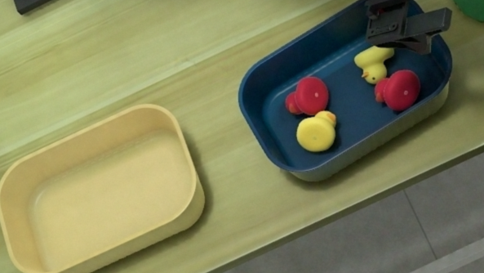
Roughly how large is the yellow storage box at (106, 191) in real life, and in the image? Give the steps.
Real size ≈ 24.0 cm
Edge pixels: (4, 238), (190, 153)
Size in pixels = sqrt((190 - 4)^2 + (238 - 153)^2) = 205 px
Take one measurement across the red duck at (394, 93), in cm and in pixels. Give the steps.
Real size ≈ 5.5 cm
Edge pixels: (377, 102), (419, 81)
Size in pixels = sqrt((419 - 377)^2 + (102 - 81)^2) = 47 px
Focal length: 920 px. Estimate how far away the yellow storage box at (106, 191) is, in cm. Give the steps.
Depth = focal length * real size / size in pixels = 920 * 24.0 / 205 = 107.7 cm
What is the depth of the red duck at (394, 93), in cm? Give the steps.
Depth = focal length * real size / size in pixels = 920 * 5.5 / 47 = 107.7 cm
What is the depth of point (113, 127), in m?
1.118
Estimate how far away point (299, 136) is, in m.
1.083
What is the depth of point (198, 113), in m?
1.156
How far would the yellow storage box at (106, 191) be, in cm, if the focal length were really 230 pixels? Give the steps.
Depth = focal length * real size / size in pixels = 230 * 24.0 / 205 = 26.9 cm
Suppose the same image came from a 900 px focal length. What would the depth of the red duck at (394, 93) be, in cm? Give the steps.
Depth = focal length * real size / size in pixels = 900 * 5.5 / 47 = 105.3 cm
